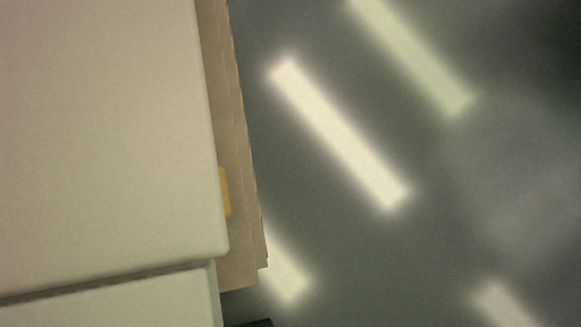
Tell me the distance from the camera to pixel (294, 209).
1) 50.3 centimeters
2) 10.7 centimeters
3) 23.3 centimeters
3) 23.3 centimeters
What's the depth of pixel (22, 201) in this frame?
1) 11.2 centimeters
2) 17.8 centimeters
1) 11.2 centimeters
i need the depth for pixel (380, 176)
1) 24.8 centimeters
2) 14.1 centimeters
3) 8.0 centimeters
4) 4.5 centimeters
1) 24.8 centimeters
Which sits in front relative to the camera, pixel (355, 220) or pixel (168, 152)?
1) pixel (355, 220)
2) pixel (168, 152)
2) pixel (168, 152)
